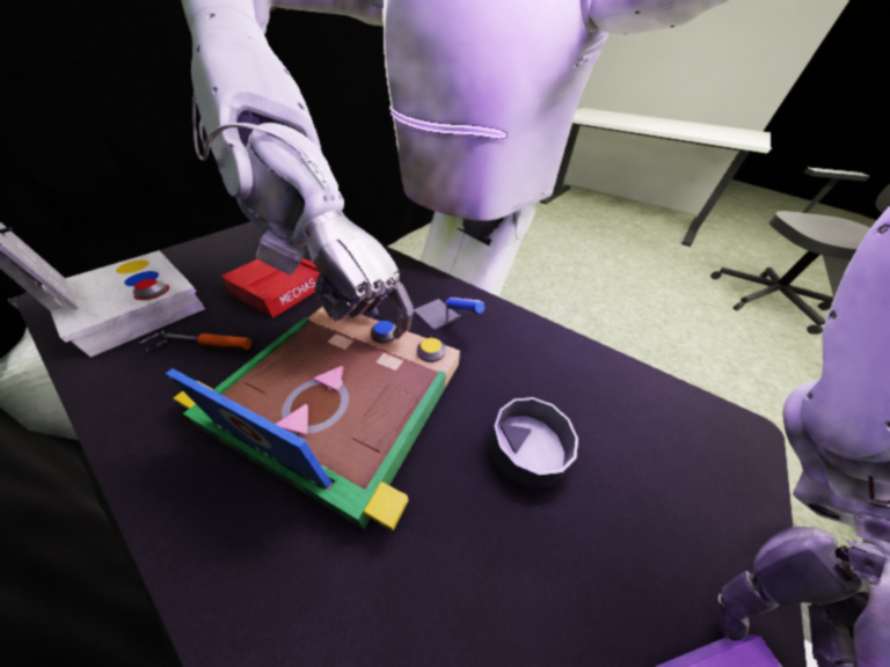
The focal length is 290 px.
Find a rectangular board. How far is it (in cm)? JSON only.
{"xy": [383, 422], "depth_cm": 36.7}
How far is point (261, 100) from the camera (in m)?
0.320
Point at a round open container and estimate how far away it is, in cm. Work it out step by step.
Position in the image: (546, 462)
Endpoints: (519, 484), (548, 403)
Apparent span = √((548 − 519)² + (484 − 403)²) = 86 px
Actual span ≈ 10.6 cm
Distance from the camera = focal length × actual span ÷ apparent span = 290 × 10.6 ÷ 86 = 35.7 cm
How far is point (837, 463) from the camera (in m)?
0.224
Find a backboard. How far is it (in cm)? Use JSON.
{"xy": [286, 446], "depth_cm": 25.8}
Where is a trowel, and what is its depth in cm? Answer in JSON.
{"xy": [435, 313], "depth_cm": 57.0}
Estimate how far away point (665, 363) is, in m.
1.506
